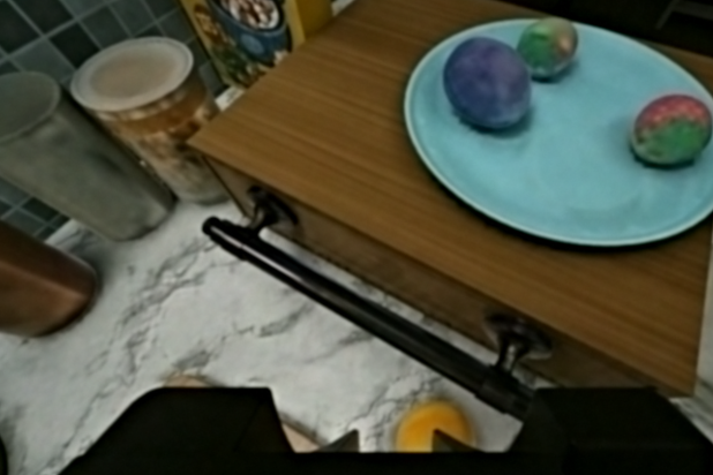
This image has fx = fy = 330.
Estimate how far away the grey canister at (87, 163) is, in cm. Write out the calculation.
Actual size ≈ 8.8 cm
Edge pixels: (59, 210), (107, 130)
Apparent size = √((107 - 59)² + (210 - 130)²) = 93 px
Depth = focal length · actual size / apparent size = 330 · 8.8 / 93 = 31.2 cm
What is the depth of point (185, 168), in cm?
33.1
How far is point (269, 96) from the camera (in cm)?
30.6
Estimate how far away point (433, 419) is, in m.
0.243
